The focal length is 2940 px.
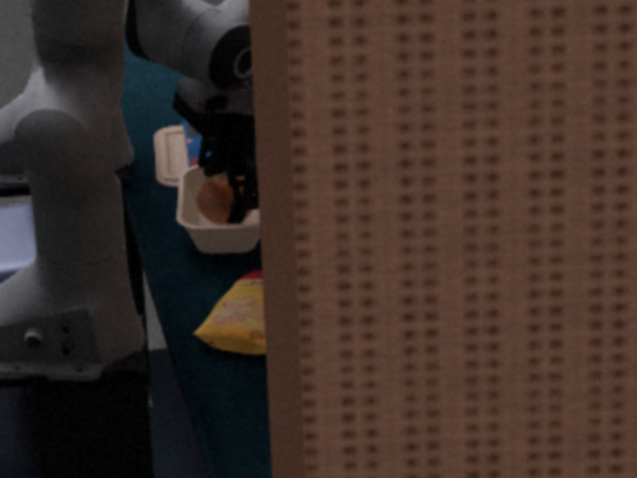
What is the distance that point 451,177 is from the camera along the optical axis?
2.82 m

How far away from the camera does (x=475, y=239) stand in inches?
112.48

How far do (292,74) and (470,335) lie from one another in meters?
0.34

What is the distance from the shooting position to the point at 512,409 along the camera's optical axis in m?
2.95

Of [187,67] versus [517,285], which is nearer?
[517,285]

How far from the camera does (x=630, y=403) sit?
2.96 meters

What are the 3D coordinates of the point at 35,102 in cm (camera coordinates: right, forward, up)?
(-32.9, 341.9, 16.0)

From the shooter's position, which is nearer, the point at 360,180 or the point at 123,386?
the point at 360,180

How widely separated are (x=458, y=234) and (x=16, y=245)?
1.13 m

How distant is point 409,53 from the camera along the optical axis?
2.76 m

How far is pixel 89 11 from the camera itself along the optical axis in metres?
3.40

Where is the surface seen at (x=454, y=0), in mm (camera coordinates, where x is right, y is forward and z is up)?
(126, 2733, 221)

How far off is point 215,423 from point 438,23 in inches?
35.88

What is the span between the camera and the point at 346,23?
274.0cm

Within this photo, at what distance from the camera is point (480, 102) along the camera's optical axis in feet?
9.14

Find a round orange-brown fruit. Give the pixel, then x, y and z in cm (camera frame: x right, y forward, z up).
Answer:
[213,206], at (-13.8, 387.5, 4.3)

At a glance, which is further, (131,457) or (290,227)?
(131,457)

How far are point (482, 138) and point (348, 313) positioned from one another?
0.750 feet
